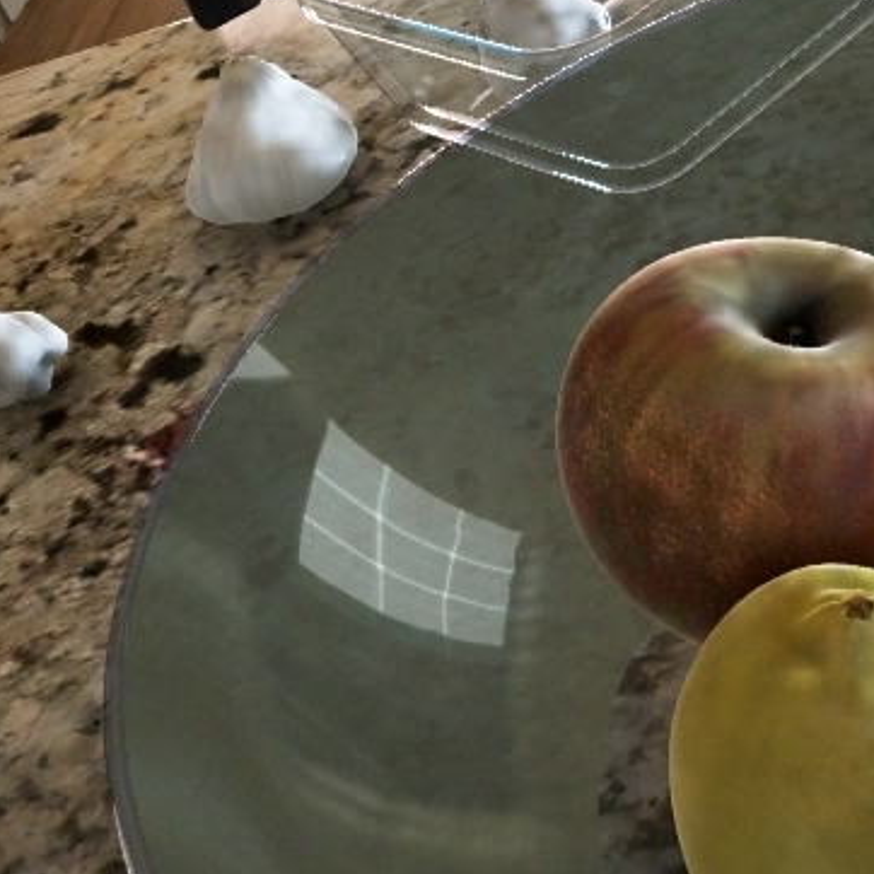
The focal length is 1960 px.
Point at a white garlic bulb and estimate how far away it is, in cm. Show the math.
Position in the image: (281, 143)
Endpoints: (200, 128), (344, 176)
Span in pixels = sqrt((344 - 200)^2 + (176 - 128)^2) = 152 px
True span: about 5.0 cm
Distance from the camera = focal length * true span / span in pixels = 1960 * 5.0 / 152 = 64.5 cm
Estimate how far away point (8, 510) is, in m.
0.561
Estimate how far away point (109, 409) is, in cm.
58.7
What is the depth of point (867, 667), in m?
0.301
